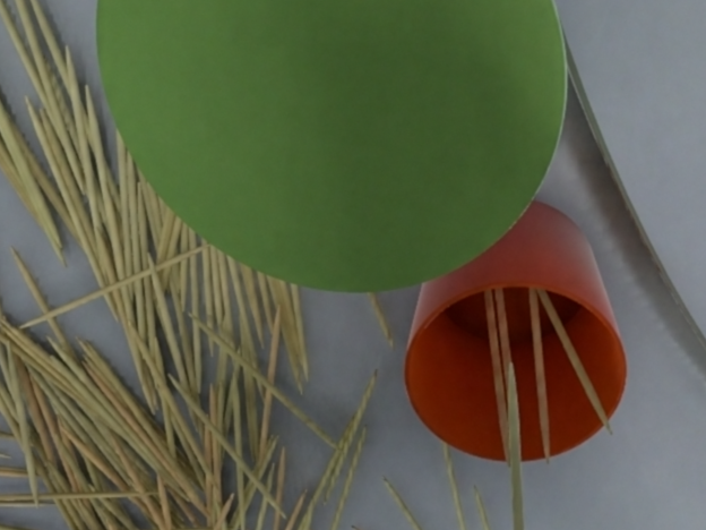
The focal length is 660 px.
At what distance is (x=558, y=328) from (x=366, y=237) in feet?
0.25

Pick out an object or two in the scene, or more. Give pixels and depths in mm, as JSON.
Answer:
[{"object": "toothpick", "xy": [517, 519], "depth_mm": 101}]

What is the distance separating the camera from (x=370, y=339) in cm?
18.7

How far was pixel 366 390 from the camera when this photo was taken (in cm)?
19.1

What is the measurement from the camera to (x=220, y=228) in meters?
0.08

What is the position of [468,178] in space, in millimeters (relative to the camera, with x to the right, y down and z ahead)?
(13, -10, 73)

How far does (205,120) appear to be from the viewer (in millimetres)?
76

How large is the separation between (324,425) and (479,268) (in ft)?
0.32

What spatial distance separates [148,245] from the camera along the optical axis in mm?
186

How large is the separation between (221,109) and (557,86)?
0.04 meters

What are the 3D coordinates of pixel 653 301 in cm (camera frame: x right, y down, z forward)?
(8.1, 1.0, 16.4)

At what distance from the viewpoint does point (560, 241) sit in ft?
0.45

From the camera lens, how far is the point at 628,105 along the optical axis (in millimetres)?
116

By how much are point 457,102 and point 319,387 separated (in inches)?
5.56

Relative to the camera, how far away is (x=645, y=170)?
0.12m
